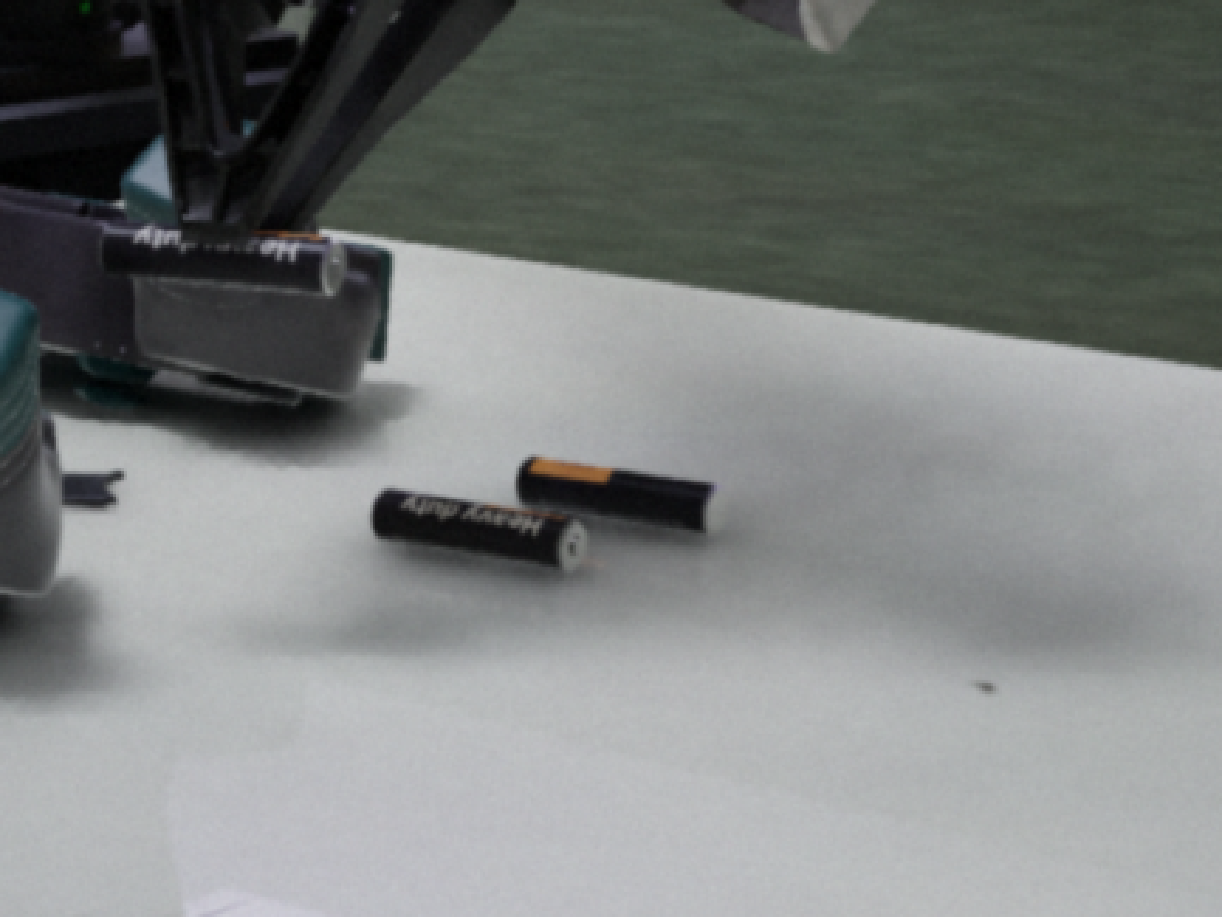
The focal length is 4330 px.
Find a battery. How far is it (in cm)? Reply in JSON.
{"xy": [540, 481], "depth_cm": 86.3}
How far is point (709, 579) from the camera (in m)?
0.814
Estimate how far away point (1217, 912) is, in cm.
63.0
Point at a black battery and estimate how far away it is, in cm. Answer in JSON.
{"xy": [266, 263], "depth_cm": 74.7}
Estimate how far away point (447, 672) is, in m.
0.752
